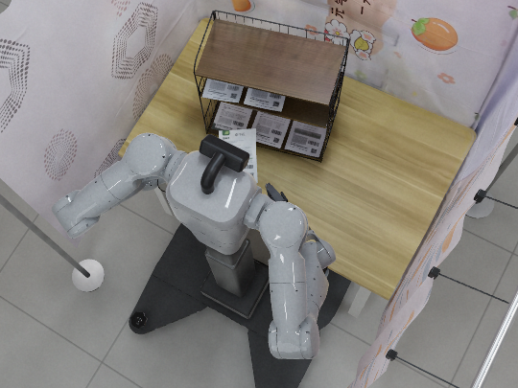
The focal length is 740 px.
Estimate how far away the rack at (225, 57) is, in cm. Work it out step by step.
Actual span ≈ 42.8 cm
Edge pixels: (193, 66), (339, 101)
Span in pixels = sqrt((339 - 193)^2 + (101 - 66)^2) = 150 px
Depth = focal length * actual span / span in pixels = 740 * 42.8 / 150 = 211.1 cm
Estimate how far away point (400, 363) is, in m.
2.828
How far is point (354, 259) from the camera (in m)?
2.262
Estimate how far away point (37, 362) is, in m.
3.026
